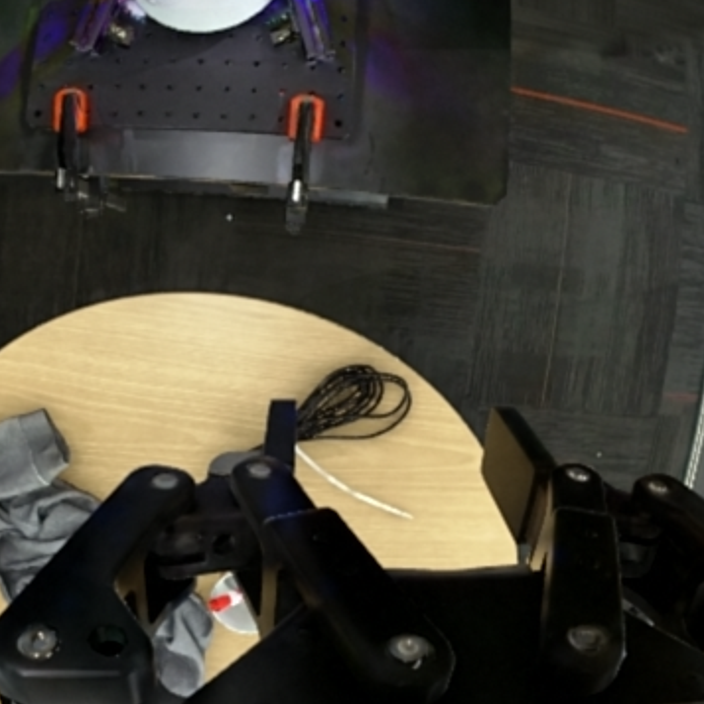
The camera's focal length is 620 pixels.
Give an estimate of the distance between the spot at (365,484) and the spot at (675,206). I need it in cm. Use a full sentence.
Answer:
The spot at (365,484) and the spot at (675,206) sit about 131.8 centimeters from each other.
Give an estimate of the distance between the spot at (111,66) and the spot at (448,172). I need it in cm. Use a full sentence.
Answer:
The spot at (111,66) and the spot at (448,172) sit about 32.5 centimeters from each other.
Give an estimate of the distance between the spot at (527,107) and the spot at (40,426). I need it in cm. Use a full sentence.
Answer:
The spot at (527,107) and the spot at (40,426) sit about 135.6 centimeters from each other.
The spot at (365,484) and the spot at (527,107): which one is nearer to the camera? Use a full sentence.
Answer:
Comparing the spot at (365,484) and the spot at (527,107), the smaller distance from the camera belongs to the spot at (365,484).
